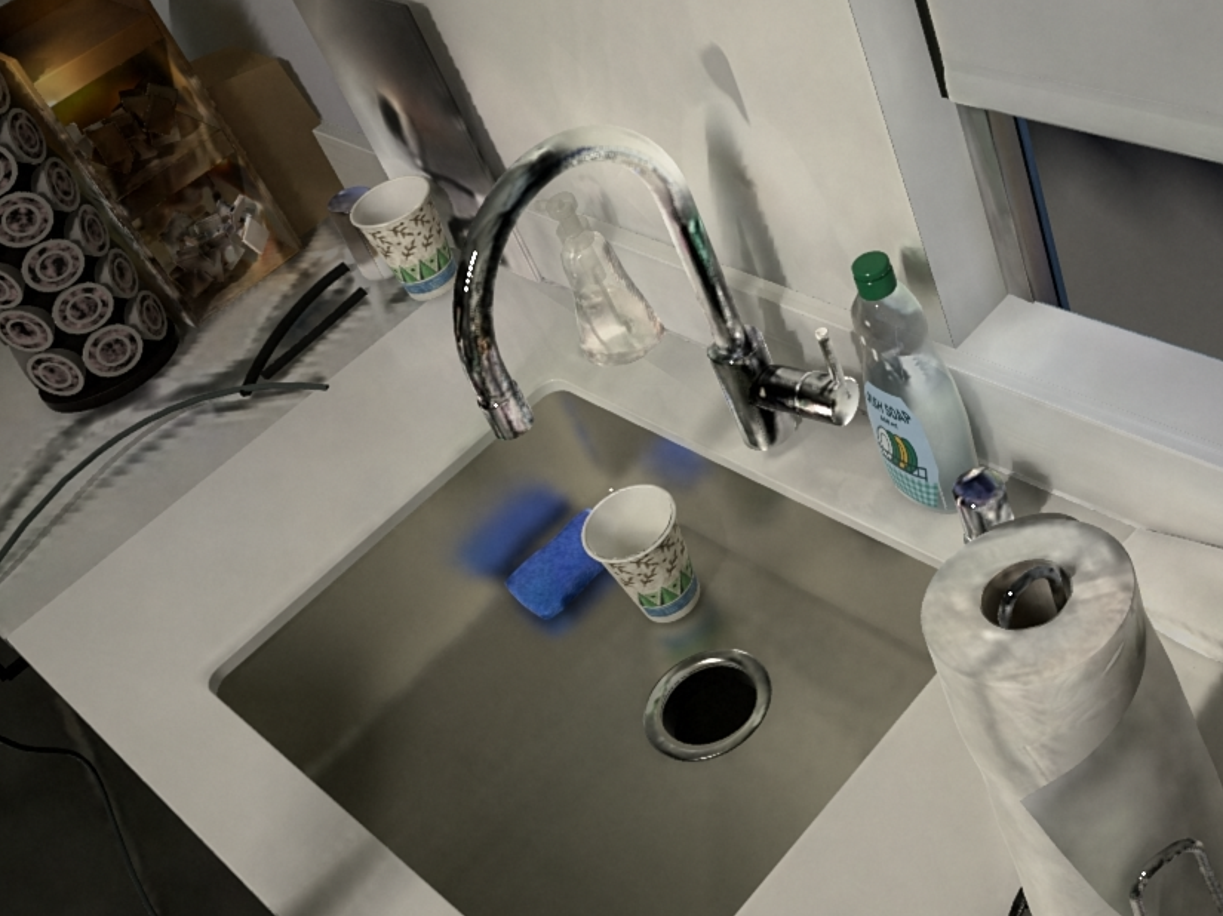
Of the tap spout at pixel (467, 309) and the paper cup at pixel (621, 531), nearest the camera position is the tap spout.
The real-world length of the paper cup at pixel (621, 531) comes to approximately 0.4 ft.
